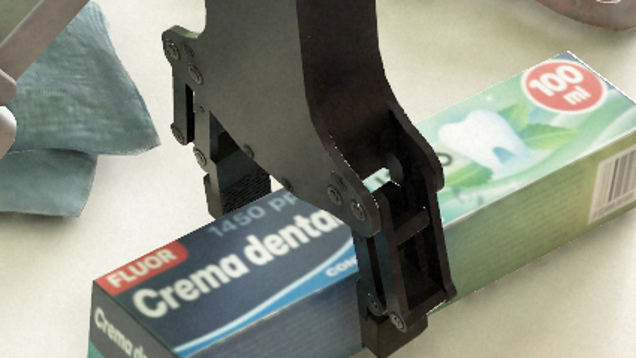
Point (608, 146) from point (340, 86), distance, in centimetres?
14
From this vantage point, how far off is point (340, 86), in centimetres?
83
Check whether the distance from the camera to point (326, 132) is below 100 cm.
yes
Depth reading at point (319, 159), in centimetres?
83
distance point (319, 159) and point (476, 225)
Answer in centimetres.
9
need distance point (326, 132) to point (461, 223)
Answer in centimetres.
9
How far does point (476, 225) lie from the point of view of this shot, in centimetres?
91
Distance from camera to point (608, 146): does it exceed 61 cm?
yes
